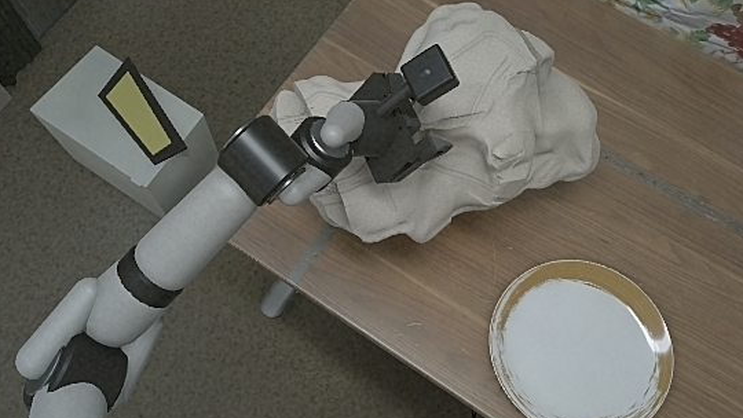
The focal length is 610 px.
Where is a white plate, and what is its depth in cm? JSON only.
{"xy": [590, 385], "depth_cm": 88.9}
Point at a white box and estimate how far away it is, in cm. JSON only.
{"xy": [123, 129], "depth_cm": 166.4}
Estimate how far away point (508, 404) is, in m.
0.887
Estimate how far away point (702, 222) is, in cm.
96.3
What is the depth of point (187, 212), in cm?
54.3
